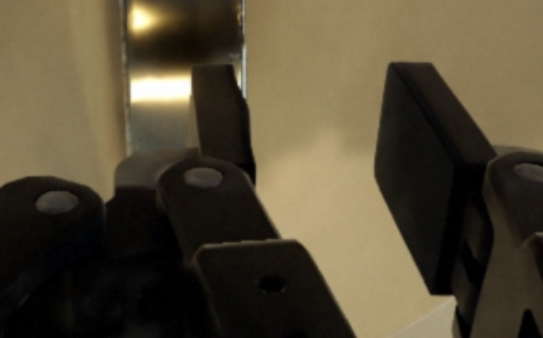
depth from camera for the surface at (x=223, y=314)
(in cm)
The camera is 9.8 cm from the surface at (x=223, y=314).
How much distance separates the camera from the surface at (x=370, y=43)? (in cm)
Approximately 23.1 cm.
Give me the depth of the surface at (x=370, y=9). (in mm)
Close to 227 mm.
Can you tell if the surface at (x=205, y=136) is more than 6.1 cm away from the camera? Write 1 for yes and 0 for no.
1
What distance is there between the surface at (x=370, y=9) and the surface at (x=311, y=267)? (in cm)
Best guess: 13.0 cm.
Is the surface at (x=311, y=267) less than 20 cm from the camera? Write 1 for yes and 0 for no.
1
